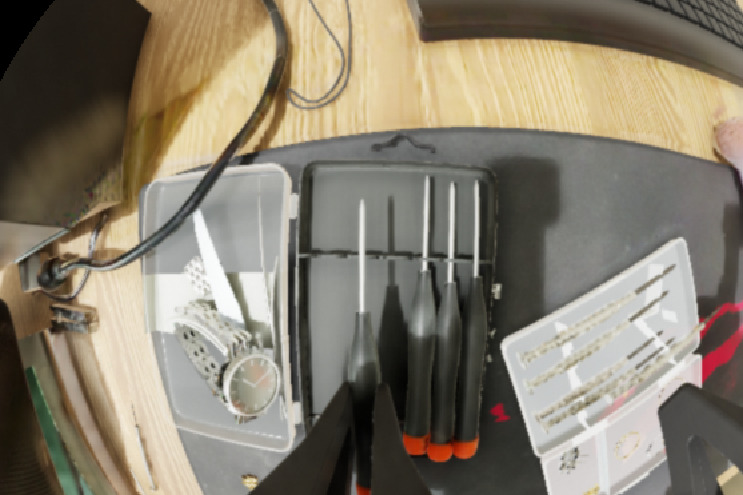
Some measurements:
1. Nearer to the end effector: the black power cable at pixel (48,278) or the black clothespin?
The black clothespin.
